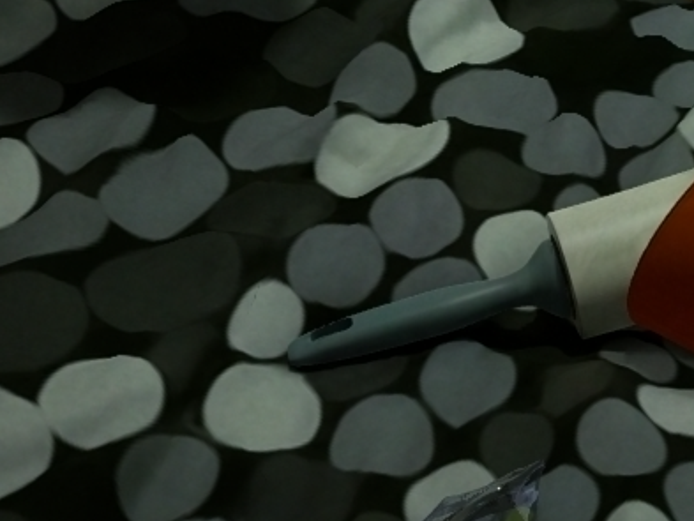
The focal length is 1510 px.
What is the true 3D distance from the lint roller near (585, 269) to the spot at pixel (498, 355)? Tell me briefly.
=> They're about 5.8cm apart.
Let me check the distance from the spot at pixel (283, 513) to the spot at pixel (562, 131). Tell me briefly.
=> About 29.2cm.
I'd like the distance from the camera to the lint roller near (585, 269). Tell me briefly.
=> About 68.1cm from the camera.
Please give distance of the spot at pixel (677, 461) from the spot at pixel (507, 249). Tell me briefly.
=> 16.7cm
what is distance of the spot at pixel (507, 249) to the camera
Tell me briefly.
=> I'd say 75.3cm.
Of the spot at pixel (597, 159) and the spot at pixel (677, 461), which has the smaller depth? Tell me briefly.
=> The spot at pixel (677, 461) is in front.
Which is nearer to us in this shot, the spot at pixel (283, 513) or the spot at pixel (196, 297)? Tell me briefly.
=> I'd say the spot at pixel (283, 513).
